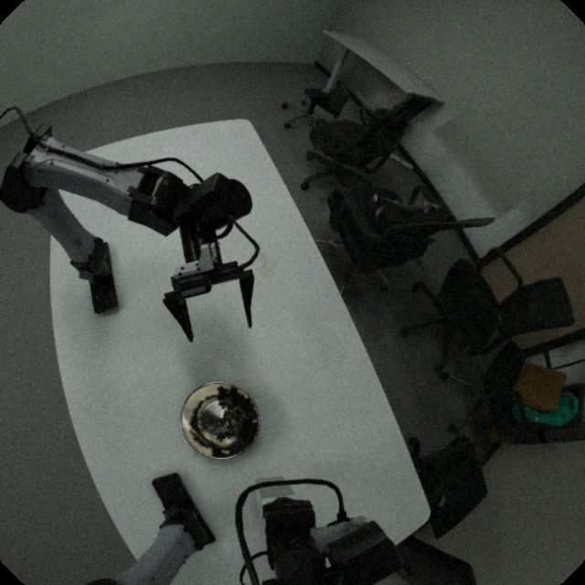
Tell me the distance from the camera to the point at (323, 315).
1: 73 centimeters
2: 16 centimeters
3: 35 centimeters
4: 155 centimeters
1
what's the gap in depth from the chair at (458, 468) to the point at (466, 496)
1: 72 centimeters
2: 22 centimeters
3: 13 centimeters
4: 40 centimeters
3
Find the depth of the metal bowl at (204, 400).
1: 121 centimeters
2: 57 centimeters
2
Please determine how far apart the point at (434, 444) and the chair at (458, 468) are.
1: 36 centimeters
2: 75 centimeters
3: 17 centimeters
2
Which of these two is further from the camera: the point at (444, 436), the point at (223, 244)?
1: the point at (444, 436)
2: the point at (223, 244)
1
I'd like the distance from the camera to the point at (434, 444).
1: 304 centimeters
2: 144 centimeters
2
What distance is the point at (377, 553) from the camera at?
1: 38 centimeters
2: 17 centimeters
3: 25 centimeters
2
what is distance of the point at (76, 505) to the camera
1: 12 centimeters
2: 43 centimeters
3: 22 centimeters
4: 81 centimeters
4
